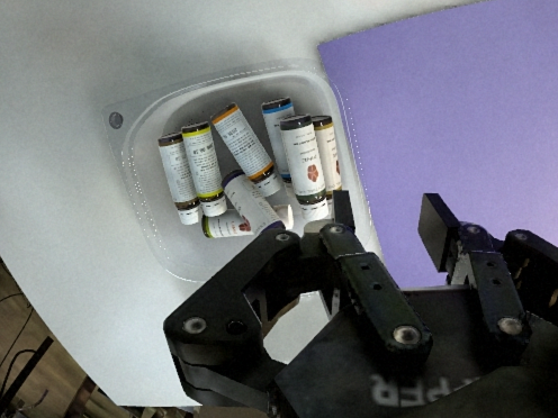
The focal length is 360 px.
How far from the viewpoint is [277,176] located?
29.1cm

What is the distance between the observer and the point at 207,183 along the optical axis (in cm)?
29.3

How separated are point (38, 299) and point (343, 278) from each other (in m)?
0.521

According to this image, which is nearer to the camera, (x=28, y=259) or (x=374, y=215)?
(x=374, y=215)

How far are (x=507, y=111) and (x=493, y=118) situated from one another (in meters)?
0.015

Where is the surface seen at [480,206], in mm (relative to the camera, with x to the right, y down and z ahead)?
(183, 1, 295)

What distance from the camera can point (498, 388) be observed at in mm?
37

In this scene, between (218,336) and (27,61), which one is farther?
(27,61)

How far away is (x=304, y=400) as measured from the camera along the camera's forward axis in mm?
65

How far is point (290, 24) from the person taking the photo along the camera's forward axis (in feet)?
0.830

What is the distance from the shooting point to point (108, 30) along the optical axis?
27.2cm

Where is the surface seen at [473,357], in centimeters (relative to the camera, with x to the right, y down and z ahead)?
(4.2, 3.5, 6.9)

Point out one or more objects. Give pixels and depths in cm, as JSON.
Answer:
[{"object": "white bottle", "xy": [174, 144], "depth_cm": 28.4}]

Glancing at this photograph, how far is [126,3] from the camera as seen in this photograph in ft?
0.852

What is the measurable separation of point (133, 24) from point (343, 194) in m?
0.243

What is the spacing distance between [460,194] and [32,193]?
0.459 meters

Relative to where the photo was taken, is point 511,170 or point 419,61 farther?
point 511,170

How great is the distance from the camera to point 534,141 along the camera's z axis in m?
0.260
